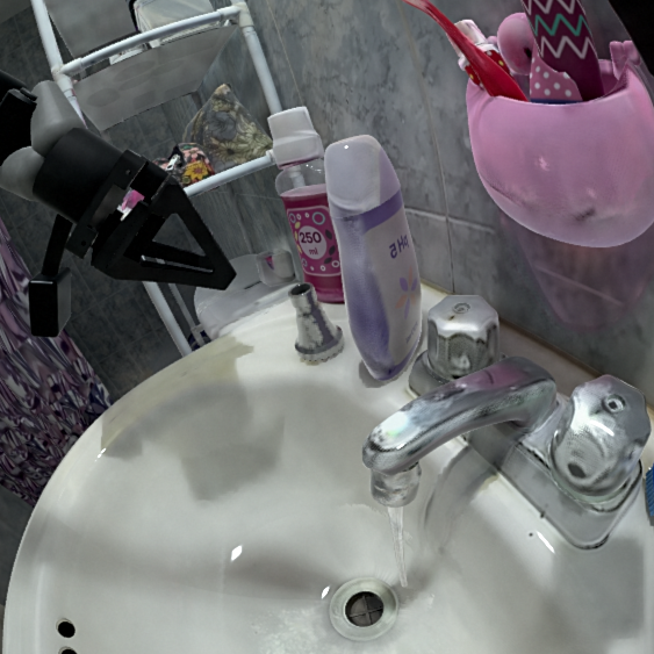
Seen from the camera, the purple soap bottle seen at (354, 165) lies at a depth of 17.3 cm.
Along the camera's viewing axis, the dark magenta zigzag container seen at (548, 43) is 9.1 cm out.
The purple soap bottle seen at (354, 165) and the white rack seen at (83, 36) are 77.3 cm apart.
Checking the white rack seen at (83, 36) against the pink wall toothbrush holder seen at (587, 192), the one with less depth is the pink wall toothbrush holder.
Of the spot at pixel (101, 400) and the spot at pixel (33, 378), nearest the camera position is the spot at pixel (33, 378).
